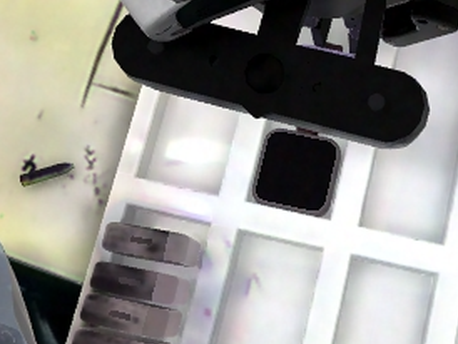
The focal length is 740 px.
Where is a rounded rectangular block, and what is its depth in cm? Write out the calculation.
Position in the image: (92, 306)
Edges: (82, 304), (179, 327)
Apparent size = sqrt((179 - 82)^2 + (327 - 304)^2) = 100 px
True size: about 5.5 cm
Depth = focal length * true size / apparent size = 740 * 5.5 / 100 = 40.7 cm
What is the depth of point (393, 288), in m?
0.44
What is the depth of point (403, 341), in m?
0.43
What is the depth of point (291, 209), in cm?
43.3
